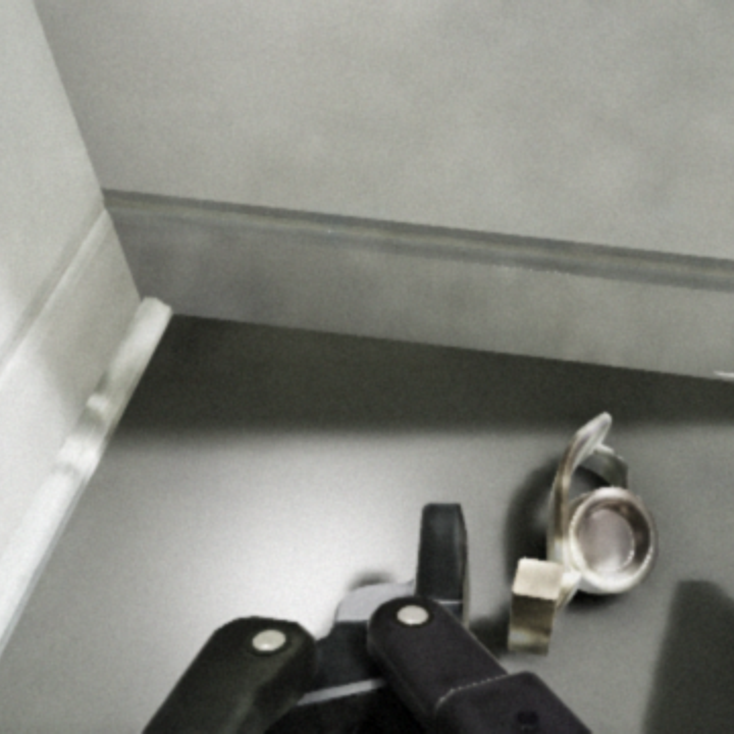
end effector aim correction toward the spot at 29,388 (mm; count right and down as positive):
[-117, -28]
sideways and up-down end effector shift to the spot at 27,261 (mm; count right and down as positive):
[-114, -53]
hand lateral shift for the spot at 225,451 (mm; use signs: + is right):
-84
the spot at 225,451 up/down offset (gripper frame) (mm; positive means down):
-7
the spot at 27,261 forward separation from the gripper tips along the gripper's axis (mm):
14
